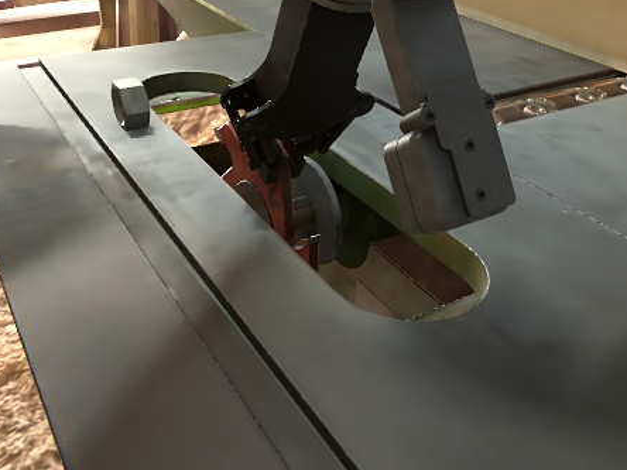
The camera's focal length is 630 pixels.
The distance between the lens and the silver hex nut at column 136, row 116 is 465 mm.
Measured from the camera, the surface at column 81, row 85 sits behind the surface at column 137, row 139 by 87 mm.
The 3D distance between the silver hex nut at column 136, row 116 and the surface at column 194, row 155 comes to 59 mm.
The camera's distance to the surface at column 194, row 155 is greater than its distance to the surface at column 89, row 264 by 113 mm.
